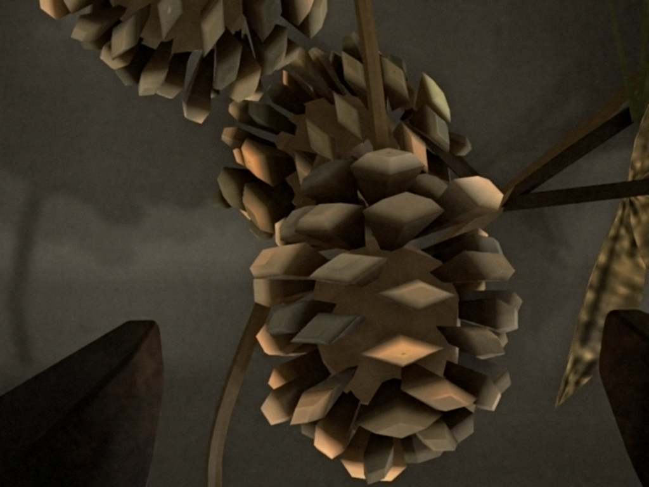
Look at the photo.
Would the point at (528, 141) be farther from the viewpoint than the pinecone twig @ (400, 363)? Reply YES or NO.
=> YES.
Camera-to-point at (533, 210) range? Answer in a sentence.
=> The distance from the camera to the point at (533, 210) comes out to 199 millimeters.
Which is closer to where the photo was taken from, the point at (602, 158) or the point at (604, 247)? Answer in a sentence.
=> Between the point at (602, 158) and the point at (604, 247), the one that comes first in depth is the point at (604, 247).
